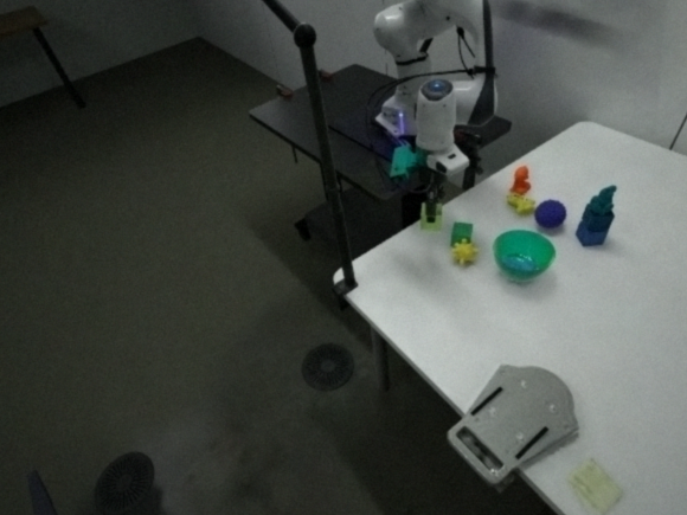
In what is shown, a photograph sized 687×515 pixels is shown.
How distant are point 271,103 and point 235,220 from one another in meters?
0.842

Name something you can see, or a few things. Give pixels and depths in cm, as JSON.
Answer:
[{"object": "green bowl", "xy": [525, 246], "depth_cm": 118.3}, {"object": "purple ball", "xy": [553, 217], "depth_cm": 121.2}, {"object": "dark blue block", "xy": [592, 217], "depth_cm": 113.5}, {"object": "pale yellow sticky note", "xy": [594, 487], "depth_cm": 79.3}]

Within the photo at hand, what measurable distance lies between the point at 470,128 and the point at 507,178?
0.222 m

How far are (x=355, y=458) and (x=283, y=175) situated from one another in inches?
71.81

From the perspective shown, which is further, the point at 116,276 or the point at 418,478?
the point at 116,276

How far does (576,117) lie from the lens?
1.675m

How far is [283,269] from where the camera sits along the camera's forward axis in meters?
2.157

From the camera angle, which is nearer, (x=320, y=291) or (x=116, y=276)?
(x=320, y=291)

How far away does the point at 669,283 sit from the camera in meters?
1.089

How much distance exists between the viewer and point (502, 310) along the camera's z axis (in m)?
1.087

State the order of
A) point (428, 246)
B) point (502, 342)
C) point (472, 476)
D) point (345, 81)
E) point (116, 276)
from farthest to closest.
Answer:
point (116, 276) → point (345, 81) → point (472, 476) → point (428, 246) → point (502, 342)

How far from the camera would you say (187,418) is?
5.408ft

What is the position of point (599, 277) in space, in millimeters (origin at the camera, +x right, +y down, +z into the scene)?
(672, 54, 1125)

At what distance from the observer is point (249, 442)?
1.557 meters

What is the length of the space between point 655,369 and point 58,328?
237.6cm

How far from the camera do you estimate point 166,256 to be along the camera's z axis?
2.329 metres

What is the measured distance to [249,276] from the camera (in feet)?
7.052

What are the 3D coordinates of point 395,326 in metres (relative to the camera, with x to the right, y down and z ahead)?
(0.131, 0.178, 1.090)
